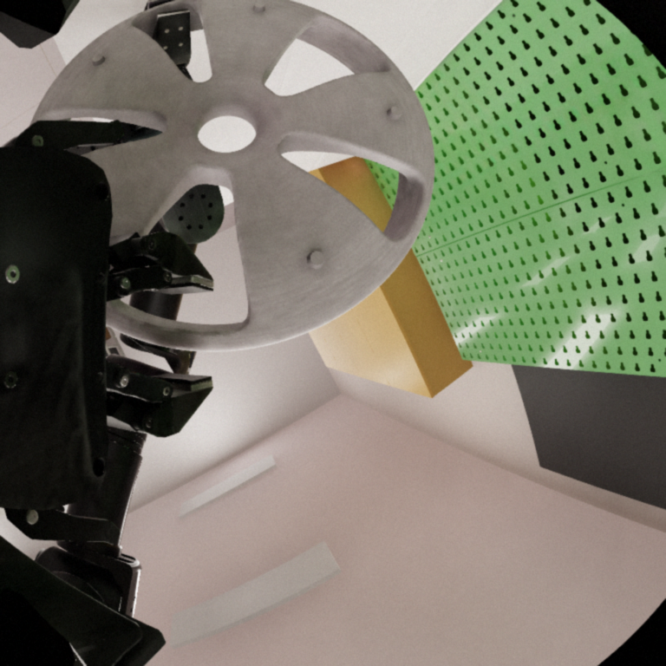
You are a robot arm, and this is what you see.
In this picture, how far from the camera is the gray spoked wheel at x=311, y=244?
18.4 centimeters

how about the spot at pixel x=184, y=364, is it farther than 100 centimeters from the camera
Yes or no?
No

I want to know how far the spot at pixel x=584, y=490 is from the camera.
119.1 centimeters

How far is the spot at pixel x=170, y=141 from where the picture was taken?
16.9 centimeters

